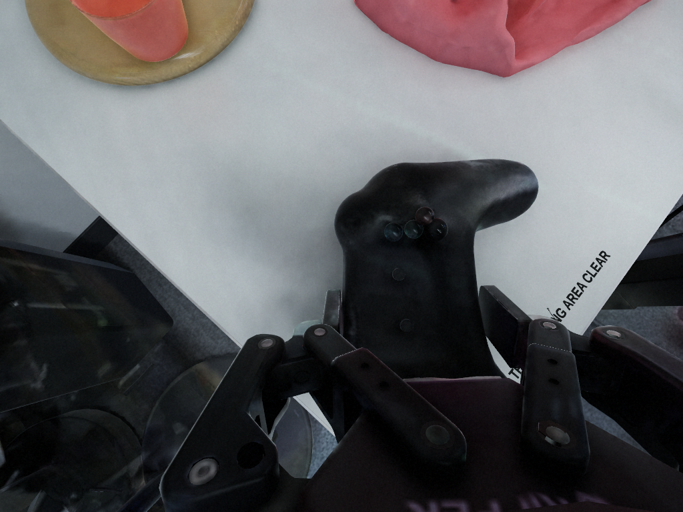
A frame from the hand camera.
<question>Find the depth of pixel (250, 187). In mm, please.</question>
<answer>approx. 214 millimeters</answer>
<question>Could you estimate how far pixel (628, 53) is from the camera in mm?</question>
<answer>approx. 231 millimeters</answer>
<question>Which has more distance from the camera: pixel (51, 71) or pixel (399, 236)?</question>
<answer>pixel (51, 71)</answer>
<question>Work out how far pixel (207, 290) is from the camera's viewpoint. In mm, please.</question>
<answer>approx. 201 millimeters</answer>
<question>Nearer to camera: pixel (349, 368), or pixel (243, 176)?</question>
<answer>pixel (349, 368)</answer>
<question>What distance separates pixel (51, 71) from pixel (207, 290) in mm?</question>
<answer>approx. 198 millimeters</answer>
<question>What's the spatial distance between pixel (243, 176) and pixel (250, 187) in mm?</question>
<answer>approx. 9 millimeters</answer>
